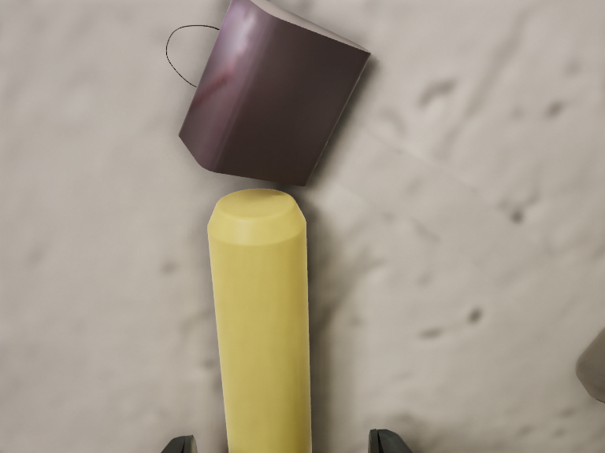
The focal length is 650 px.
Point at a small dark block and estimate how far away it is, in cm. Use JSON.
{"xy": [282, 113], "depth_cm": 7.7}
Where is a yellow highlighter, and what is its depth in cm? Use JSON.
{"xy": [280, 419], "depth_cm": 9.0}
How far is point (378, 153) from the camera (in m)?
0.088
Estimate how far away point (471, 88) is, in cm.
8.5
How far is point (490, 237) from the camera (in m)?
0.094
